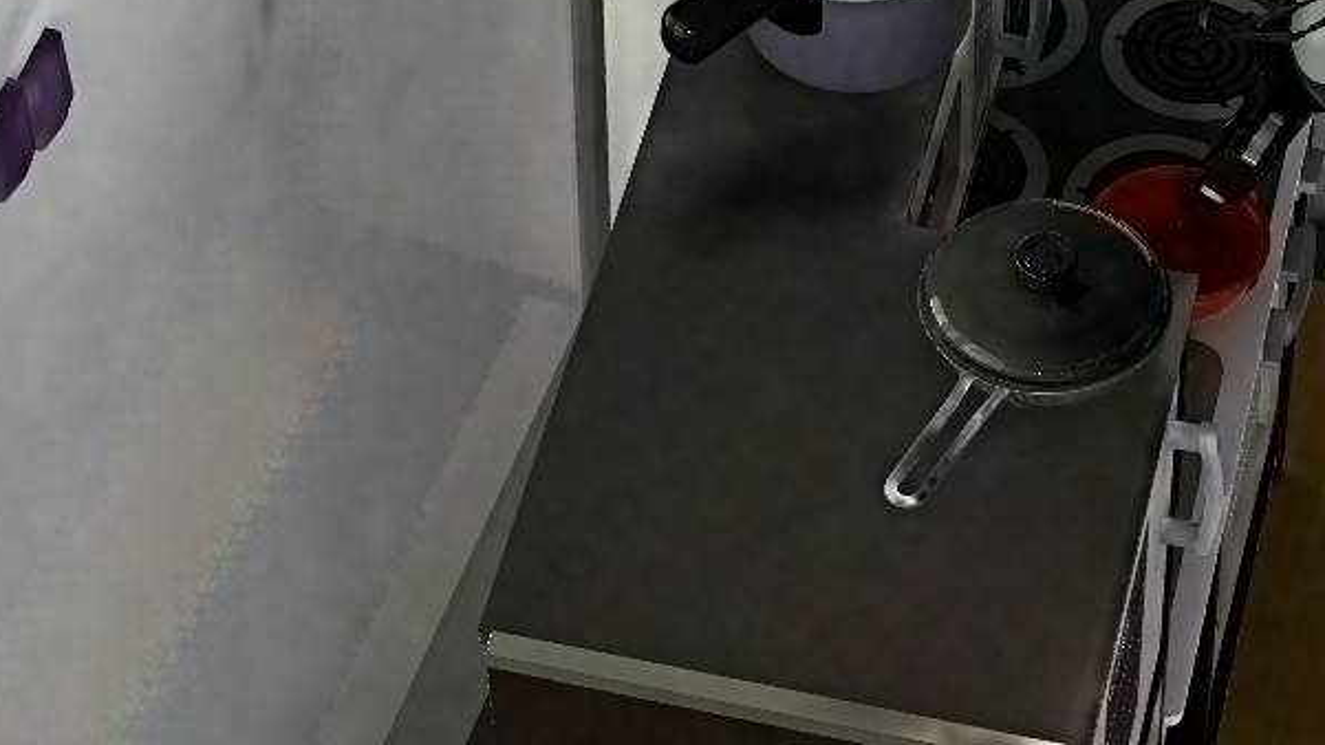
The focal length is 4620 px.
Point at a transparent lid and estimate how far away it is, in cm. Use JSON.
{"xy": [1030, 298], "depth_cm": 226.5}
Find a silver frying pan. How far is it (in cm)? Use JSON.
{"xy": [1015, 393], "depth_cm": 225.3}
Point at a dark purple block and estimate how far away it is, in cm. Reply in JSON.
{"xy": [49, 82], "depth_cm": 234.7}
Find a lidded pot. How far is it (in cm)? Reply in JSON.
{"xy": [905, 38], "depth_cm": 239.7}
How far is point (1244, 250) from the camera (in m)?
2.77
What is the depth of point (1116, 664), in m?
2.25
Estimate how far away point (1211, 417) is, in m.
2.71
